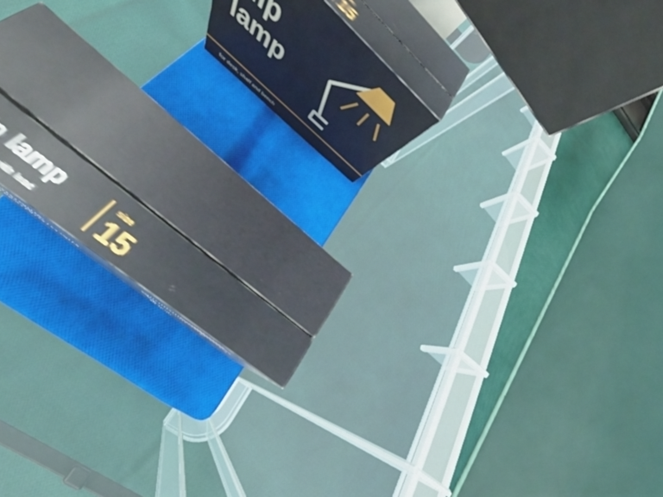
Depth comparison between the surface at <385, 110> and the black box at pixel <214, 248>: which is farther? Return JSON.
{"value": "surface at <385, 110>"}

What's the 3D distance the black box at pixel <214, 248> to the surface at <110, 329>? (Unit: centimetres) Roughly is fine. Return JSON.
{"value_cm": 10}

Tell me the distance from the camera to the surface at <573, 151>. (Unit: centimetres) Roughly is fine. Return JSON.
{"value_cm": 48}

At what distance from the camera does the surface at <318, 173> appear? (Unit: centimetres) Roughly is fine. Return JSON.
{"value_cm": 24}

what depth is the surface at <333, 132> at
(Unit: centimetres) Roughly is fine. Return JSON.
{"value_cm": 22}

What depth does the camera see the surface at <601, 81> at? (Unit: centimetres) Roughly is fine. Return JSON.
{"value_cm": 7}

